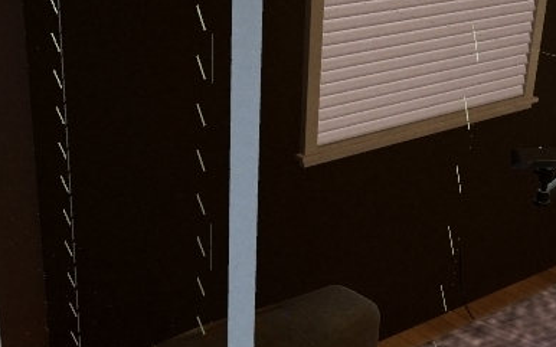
The point at x=149, y=339 sits 9.8 ft from the camera.
Between the point at x=49, y=131 and the point at x=327, y=212, the object deeper in the scene is the point at x=327, y=212.
Along the camera's viewing axis, the point at x=143, y=69 is 8.7 ft out.
Measured in 3D, the distance from the point at x=49, y=131 to the point at x=143, y=69 is 1.1 ft.
The real-world distance between the point at x=301, y=79 and the point at x=272, y=177 is approximately 1.1 ft.
The point at x=134, y=209 has a depth from the camera of 9.1 ft.
